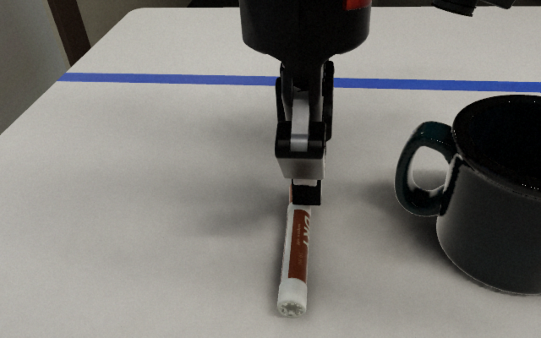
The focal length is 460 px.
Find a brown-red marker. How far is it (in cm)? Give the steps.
Pixel: (296, 236)
Opposite edges: (283, 259), (307, 261)
Size in pixels = √((307 - 283)² + (261 - 259)²) = 24 px
Real size ≈ 1.6 cm
Distance = focal length × real size / size in pixels = 460 × 1.6 / 24 = 30.7 cm
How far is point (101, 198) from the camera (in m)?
0.39
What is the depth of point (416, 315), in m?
0.29
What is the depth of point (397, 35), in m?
0.63
